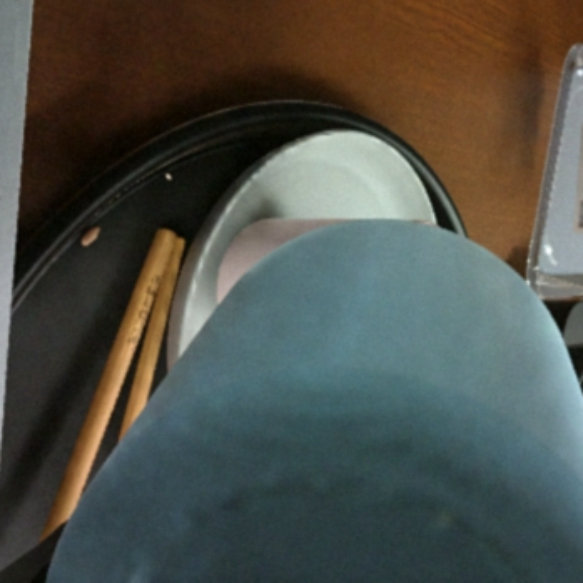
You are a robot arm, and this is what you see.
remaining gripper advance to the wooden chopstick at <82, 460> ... 14.6 centimetres
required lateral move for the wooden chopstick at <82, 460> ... left
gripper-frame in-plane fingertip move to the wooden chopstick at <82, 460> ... 10.2 centimetres to the left, then 10.2 centimetres down
